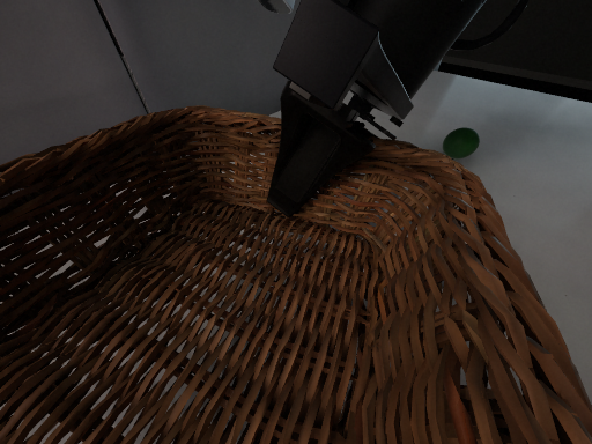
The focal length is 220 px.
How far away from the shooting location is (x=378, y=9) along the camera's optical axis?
0.292 feet

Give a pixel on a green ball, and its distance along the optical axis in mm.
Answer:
(465, 140), 312 mm

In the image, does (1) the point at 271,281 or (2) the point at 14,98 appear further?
(2) the point at 14,98

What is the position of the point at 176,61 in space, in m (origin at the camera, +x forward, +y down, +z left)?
(0.327, -0.234, 0.175)

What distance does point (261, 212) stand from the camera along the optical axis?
0.161m

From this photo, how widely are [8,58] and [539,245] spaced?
1.877 ft

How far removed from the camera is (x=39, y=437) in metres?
0.070

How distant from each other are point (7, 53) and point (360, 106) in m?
0.345

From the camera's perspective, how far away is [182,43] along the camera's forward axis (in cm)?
32.1

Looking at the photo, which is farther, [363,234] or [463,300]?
[363,234]

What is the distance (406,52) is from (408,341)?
114mm

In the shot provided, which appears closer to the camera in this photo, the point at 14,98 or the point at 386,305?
the point at 386,305

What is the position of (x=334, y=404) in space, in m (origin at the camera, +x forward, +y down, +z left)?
(0.080, 0.065, -0.014)

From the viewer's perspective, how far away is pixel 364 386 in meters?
0.083

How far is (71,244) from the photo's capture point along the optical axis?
0.112 metres

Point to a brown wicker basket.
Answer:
(413,408)

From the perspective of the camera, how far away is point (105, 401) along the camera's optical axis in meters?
0.077

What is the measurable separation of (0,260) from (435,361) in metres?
0.166

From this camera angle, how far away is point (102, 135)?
0.121 m
